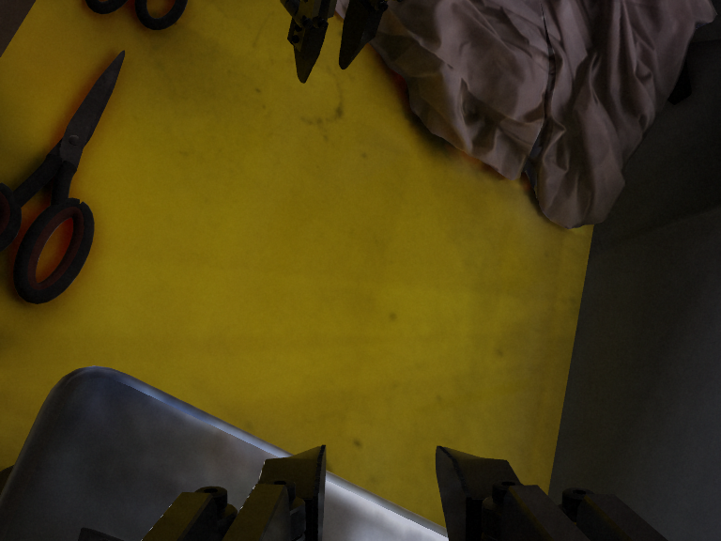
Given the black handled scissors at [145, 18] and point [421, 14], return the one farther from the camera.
point [421, 14]

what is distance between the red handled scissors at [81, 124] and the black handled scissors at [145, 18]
0.099 m

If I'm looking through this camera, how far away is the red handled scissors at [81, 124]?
0.550 m

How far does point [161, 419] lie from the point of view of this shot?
0.358 m

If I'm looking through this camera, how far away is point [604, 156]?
0.761 m

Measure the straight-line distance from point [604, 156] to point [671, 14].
0.146 m

